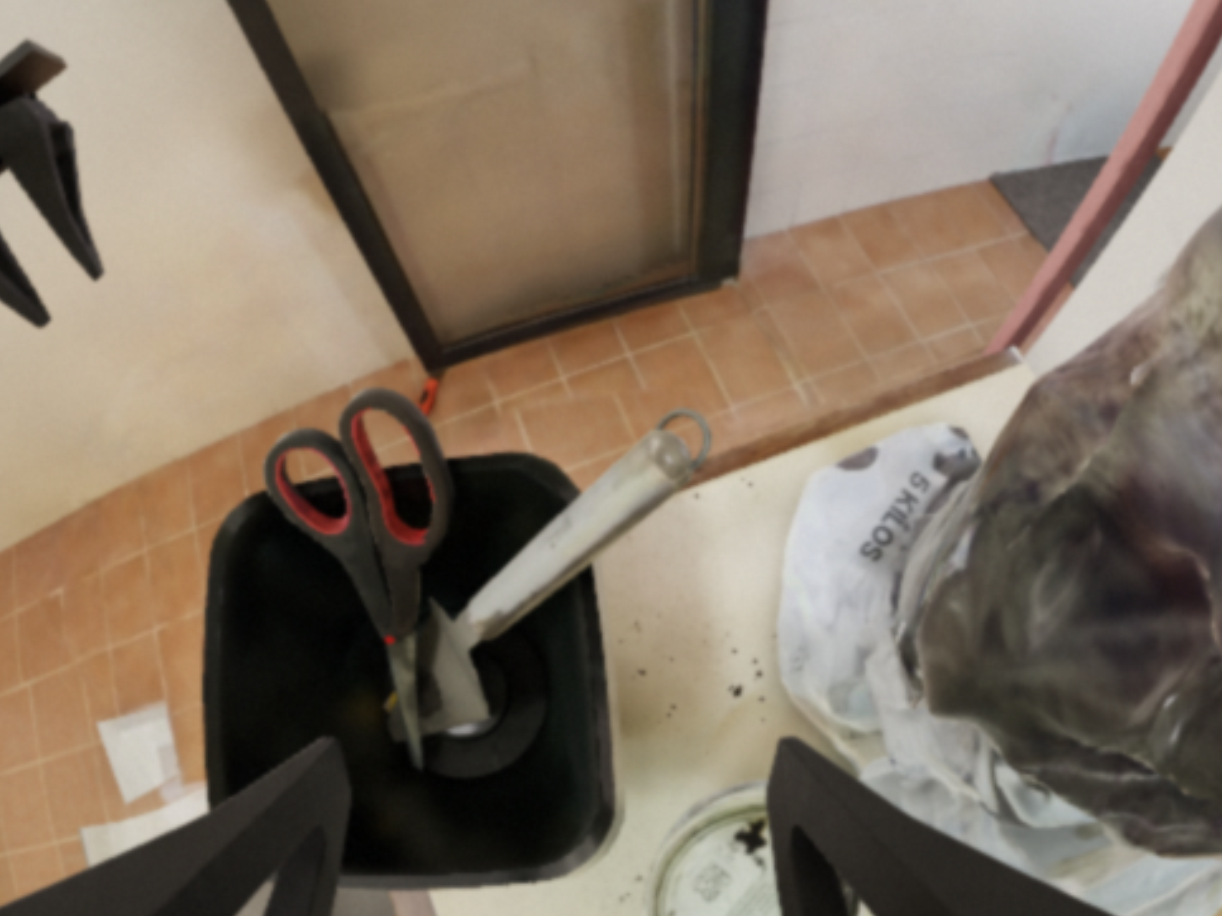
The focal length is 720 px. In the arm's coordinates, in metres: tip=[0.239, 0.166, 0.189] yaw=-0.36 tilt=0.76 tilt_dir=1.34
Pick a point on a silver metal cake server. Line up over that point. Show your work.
Silver metal cake server: pixel (436, 684)
Spot straight below the gripper: (607, 766)
Gap right in the picture ≈ -0.091 m
Gap up in the picture ≈ 0.037 m
Picture right, in the arm's axes = (cos(yaw), sin(yaw)) = (cos(-0.36), sin(-0.36)) = (0.936, -0.352)
Picture up, in the arm's axes = (-sin(yaw), cos(yaw)) = (0.352, 0.936)
Move = gap right * picture right + gap up * picture up = -0.091 * (0.936, -0.352) + 0.037 * (0.352, 0.936) = (-0.072, 0.067) m
Goal = tip + move = (0.239, 0.166) + (-0.072, 0.067) = (0.167, 0.233) m
Length of the move = sqrt((-0.072)^2 + 0.067^2) = 0.098 m
Lined up before moving (within 0.02 m)? 0.098 >= 0.02, so no
